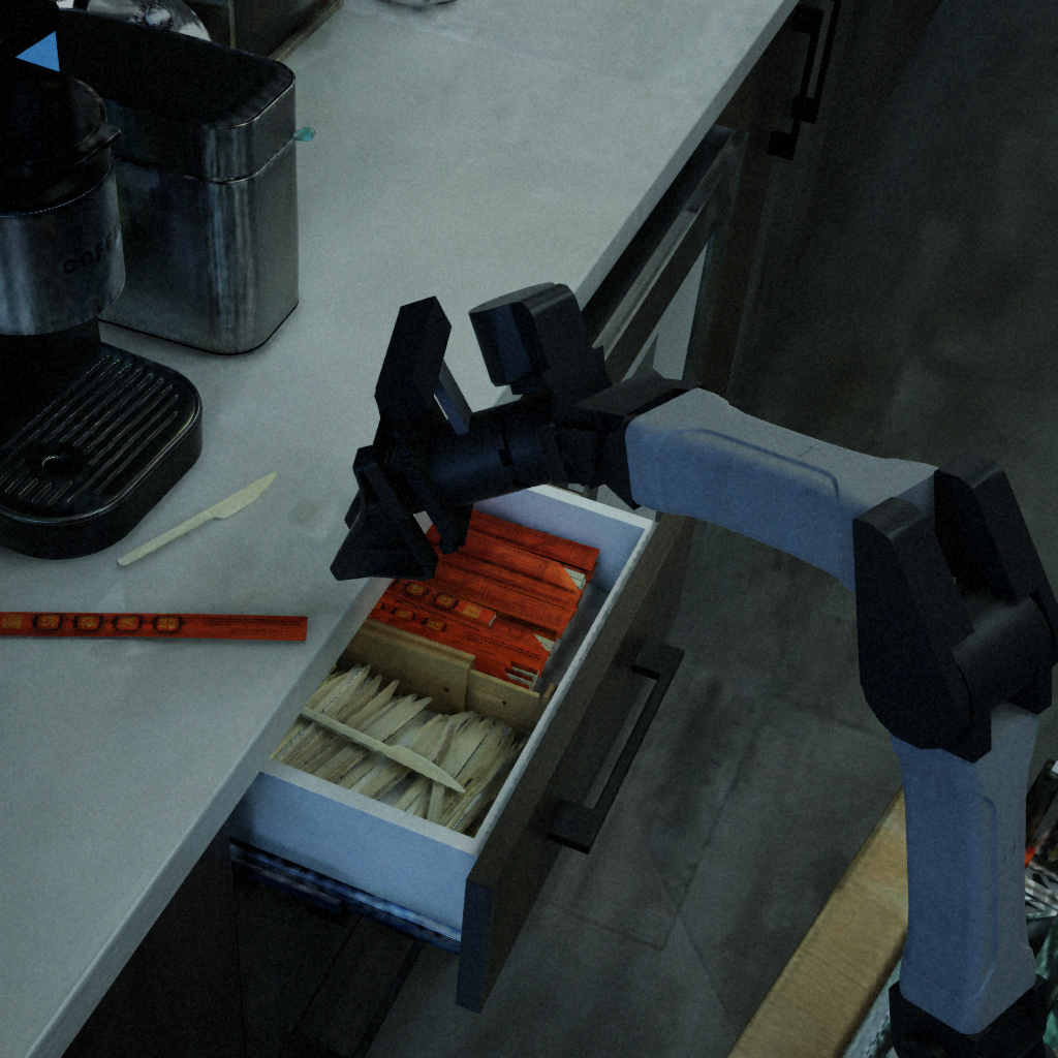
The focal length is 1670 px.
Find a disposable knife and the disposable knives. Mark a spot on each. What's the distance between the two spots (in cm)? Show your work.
Disposable knife: at (219, 507), depth: about 127.1 cm
Disposable knives: at (359, 689), depth: about 131.5 cm
Difference across the image: about 17.5 cm
Depth difference = 131.5 - 127.1 = 4.4 cm
Distance = sqrt(difference across the image^2 + depth difference^2) = sqrt(17.5^2 + 4.4^2) = 18.0 cm
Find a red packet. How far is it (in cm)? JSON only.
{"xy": [251, 626], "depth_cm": 118.1}
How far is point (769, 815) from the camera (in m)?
2.192
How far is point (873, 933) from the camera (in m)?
1.215
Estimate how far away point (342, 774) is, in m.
1.262
